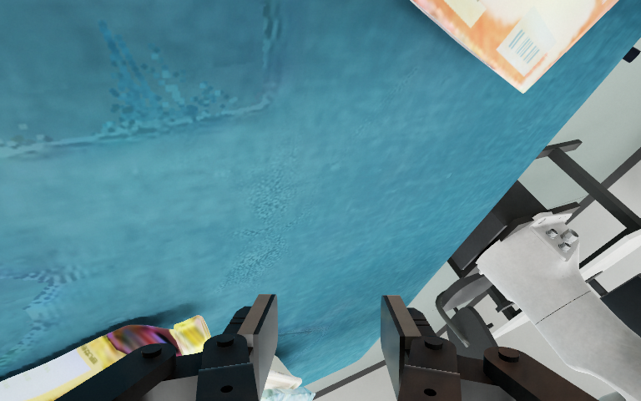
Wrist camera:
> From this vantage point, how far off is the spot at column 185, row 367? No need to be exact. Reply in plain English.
11 centimetres or so.
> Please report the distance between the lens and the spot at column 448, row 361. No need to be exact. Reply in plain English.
About 10 centimetres.
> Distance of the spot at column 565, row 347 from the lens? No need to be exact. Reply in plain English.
Looks like 62 centimetres.
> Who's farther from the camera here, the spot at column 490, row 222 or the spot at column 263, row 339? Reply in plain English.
the spot at column 490, row 222
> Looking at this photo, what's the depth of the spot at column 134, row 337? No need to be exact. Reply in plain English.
The spot at column 134, row 337 sits about 33 centimetres away.
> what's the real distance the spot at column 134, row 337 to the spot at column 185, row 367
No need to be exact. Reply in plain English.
About 26 centimetres.
